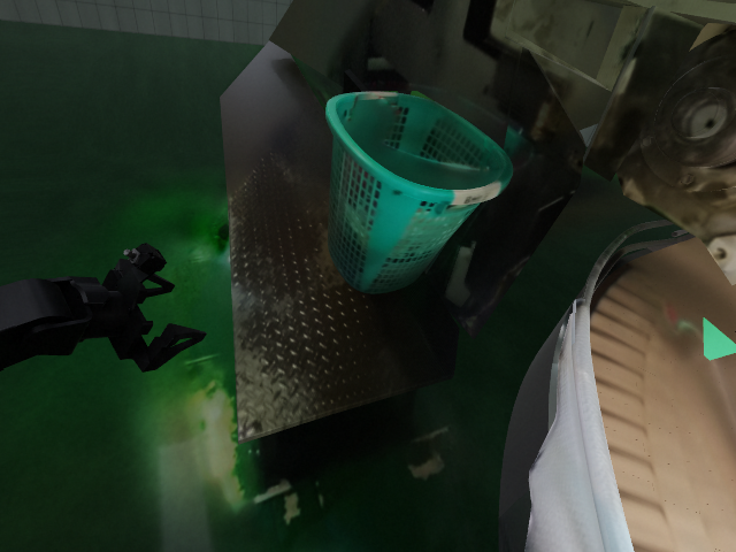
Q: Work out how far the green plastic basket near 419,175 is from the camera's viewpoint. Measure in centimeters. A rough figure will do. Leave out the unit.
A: 123
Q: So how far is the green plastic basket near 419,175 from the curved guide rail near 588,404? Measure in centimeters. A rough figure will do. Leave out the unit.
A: 99
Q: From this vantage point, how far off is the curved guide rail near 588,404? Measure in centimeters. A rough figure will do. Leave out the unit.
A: 34
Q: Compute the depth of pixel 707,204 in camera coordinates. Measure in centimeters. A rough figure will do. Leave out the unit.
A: 39
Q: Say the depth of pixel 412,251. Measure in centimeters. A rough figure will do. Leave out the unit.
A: 79
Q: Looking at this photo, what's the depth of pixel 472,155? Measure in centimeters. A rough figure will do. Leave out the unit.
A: 91
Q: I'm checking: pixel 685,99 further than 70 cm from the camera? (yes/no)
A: No
